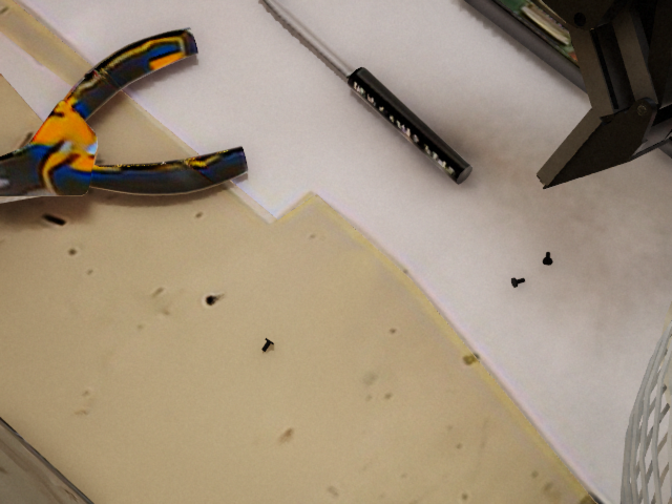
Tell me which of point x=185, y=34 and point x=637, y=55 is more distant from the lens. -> point x=185, y=34
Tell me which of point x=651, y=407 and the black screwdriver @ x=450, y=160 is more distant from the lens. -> black screwdriver @ x=450, y=160
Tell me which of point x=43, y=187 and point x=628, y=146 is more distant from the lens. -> point x=43, y=187
